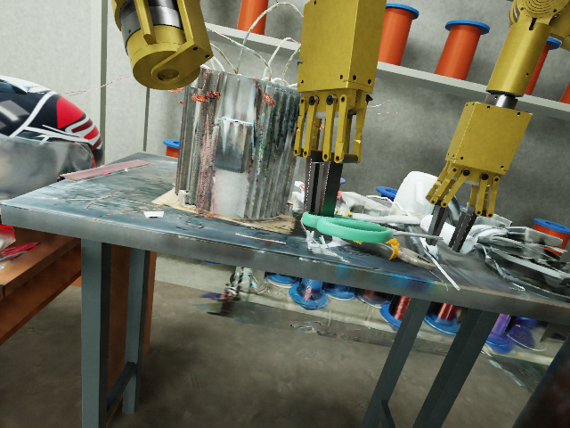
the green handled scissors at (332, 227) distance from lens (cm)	32
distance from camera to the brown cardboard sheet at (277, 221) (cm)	59
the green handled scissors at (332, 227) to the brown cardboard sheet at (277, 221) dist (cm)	28
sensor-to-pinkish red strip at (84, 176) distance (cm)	60
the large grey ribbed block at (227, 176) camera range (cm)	53
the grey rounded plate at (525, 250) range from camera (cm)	60
